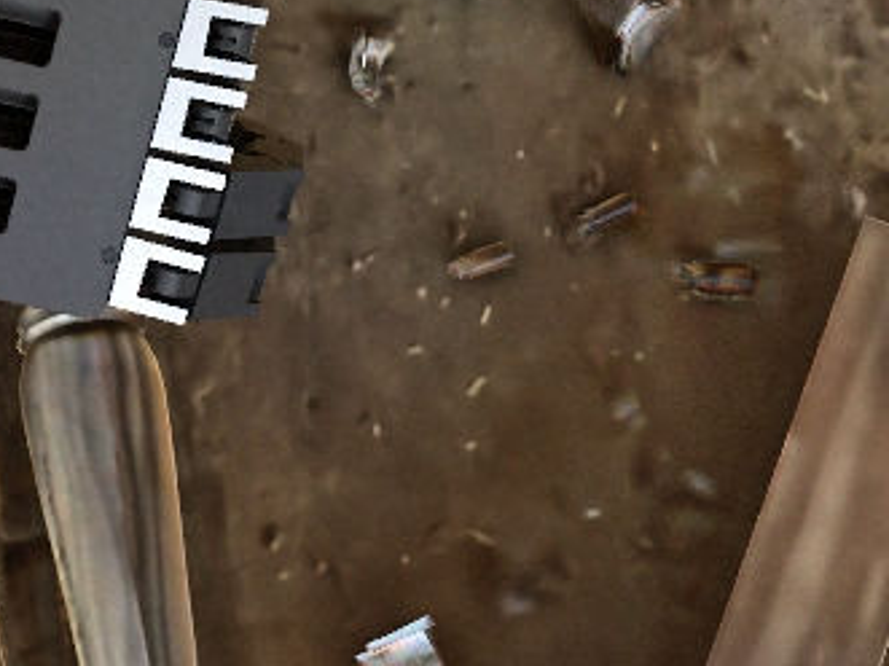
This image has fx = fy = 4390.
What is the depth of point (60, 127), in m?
1.50
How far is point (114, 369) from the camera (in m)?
1.64
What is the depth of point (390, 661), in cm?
163.0
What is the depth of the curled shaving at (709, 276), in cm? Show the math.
Physical span ≈ 2.7 cm
Endpoints: (679, 276), (748, 276)
Span in pixels = 748 - 679 = 69 px
Depth = focal length · physical span / span in pixels = 4390 · 2.7 / 69 = 171.8 cm
